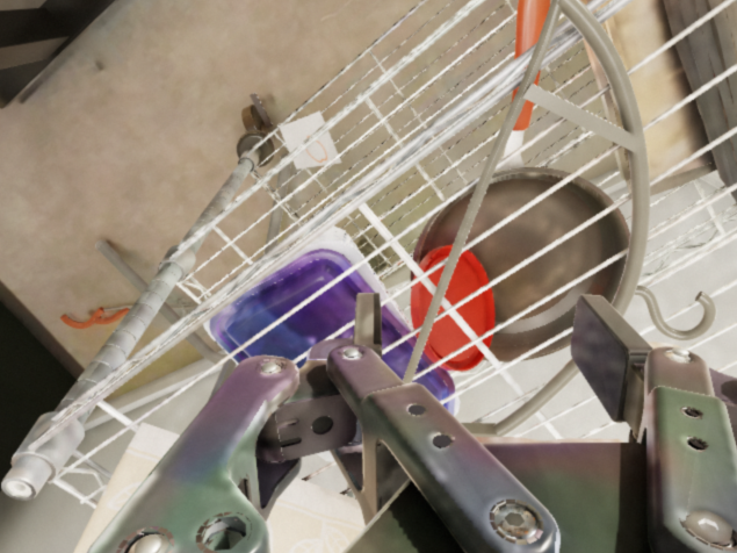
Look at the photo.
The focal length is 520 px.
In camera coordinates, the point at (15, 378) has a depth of 1411 mm.
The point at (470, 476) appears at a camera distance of 76 mm.
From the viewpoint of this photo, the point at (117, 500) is 325 mm away.
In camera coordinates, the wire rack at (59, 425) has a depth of 371 mm.
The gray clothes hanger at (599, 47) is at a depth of 236 mm.
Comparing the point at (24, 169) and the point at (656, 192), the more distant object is the point at (24, 169).
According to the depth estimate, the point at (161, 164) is 1287 mm from the camera.
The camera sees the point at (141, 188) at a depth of 1317 mm.
